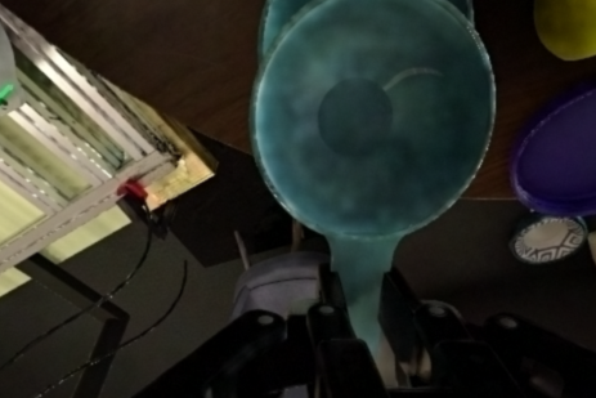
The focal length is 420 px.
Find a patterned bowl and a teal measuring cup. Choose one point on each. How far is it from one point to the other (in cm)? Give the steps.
Patterned bowl: at (542, 244), depth: about 121.2 cm
Teal measuring cup: at (362, 90), depth: about 16.7 cm
Offset in the image plane: about 70.4 cm
Depth offset = 121.2 - 16.7 = 104.5 cm
Total distance = sqrt(offset in the image plane^2 + depth offset^2) = sqrt(70.4^2 + 104.5^2) = 126.0 cm
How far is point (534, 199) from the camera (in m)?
0.285
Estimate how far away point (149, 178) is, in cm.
58.1
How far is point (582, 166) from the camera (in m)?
0.269
